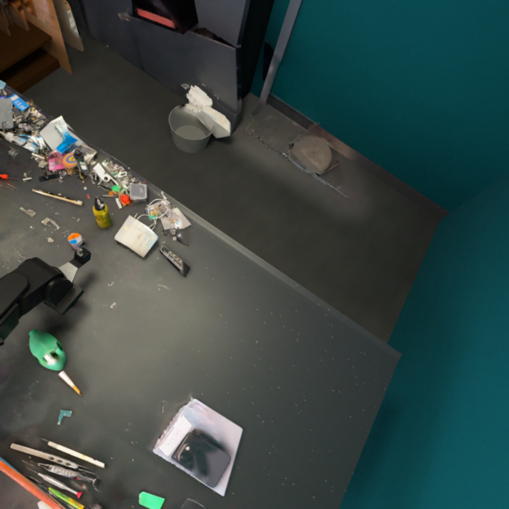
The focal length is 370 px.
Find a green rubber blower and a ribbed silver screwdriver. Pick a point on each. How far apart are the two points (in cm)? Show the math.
Green rubber blower: pixel (53, 358), depth: about 79.8 cm
Ribbed silver screwdriver: pixel (54, 467), depth: about 74.8 cm
Difference in the image plane: about 21.0 cm
Depth difference = 79.8 - 74.8 = 5.0 cm
Straight-line distance = sqrt(difference in the image plane^2 + depth difference^2) = sqrt(21.0^2 + 5.0^2) = 21.6 cm
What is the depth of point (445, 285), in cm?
169.4
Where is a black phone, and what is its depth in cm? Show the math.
Pixel: (191, 457)
Edge pixels: (177, 445), (223, 473)
Apparent span = sqrt((223 - 177)^2 + (473 - 445)^2) = 54 px
Actual span: about 11.7 cm
Distance = focal length * actual span / apparent span = 370 * 11.7 / 54 = 80.2 cm
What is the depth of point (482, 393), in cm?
108.9
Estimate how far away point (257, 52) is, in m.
2.02
